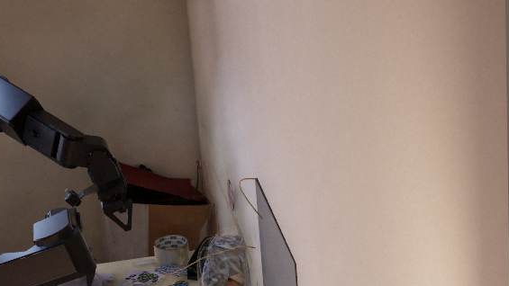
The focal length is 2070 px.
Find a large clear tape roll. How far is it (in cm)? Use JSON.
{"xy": [171, 246], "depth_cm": 492.3}
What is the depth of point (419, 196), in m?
2.70
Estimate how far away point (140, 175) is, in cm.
512.2
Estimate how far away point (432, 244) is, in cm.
266.2
